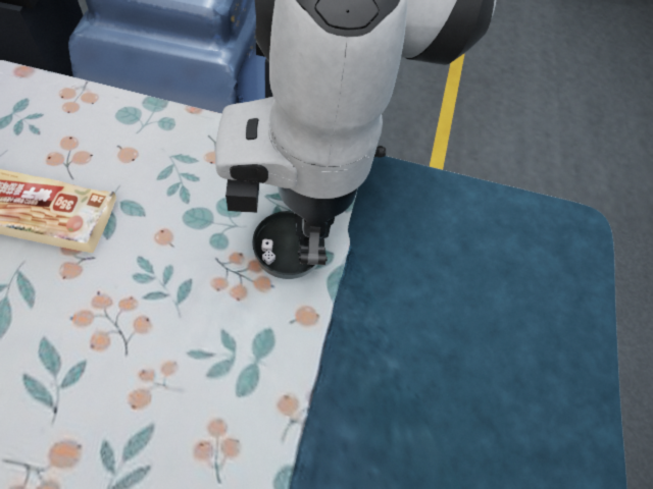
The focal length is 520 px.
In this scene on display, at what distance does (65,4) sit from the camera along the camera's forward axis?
0.85m

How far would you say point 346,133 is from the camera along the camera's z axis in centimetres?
35.9

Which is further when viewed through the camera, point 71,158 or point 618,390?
point 71,158

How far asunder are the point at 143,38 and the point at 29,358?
1.695 ft

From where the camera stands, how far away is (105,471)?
1.604ft

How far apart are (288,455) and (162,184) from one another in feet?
1.15

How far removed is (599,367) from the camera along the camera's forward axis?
1.925 feet

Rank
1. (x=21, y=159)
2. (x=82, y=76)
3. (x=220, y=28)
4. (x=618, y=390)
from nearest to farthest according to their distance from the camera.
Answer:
(x=618, y=390), (x=21, y=159), (x=220, y=28), (x=82, y=76)

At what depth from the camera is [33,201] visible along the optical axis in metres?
0.58

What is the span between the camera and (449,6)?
0.37 metres

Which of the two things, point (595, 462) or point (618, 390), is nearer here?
point (595, 462)

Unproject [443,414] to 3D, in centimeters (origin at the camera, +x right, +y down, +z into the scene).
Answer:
(12.3, 17.9, 54.5)

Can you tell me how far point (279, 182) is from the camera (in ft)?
1.38

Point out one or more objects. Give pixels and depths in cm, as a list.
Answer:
- yellow snack box (72,213): 57.9 cm

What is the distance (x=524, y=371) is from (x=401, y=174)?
283mm

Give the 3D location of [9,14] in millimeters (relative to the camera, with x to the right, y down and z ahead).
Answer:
(-462, -336, 755)

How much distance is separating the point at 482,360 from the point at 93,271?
44.4 centimetres

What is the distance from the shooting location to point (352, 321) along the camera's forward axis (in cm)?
58.2
